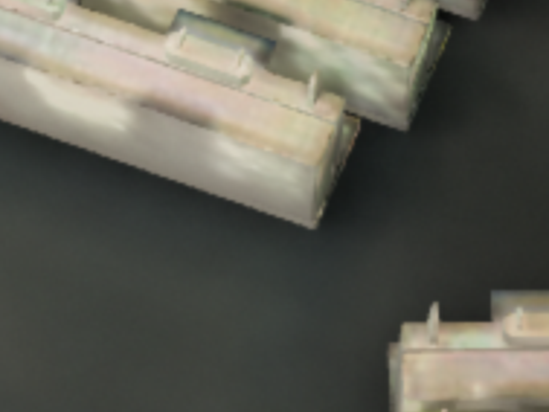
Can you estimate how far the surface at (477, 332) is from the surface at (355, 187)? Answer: about 55mm
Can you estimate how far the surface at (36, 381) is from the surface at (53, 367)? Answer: about 4mm
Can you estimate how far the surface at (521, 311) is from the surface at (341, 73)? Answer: about 70mm
